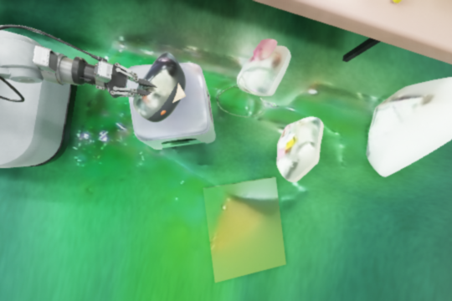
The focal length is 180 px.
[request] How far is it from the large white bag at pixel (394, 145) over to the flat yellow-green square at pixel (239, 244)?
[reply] about 48.0 inches
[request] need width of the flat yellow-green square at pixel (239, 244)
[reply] about 19.2 inches
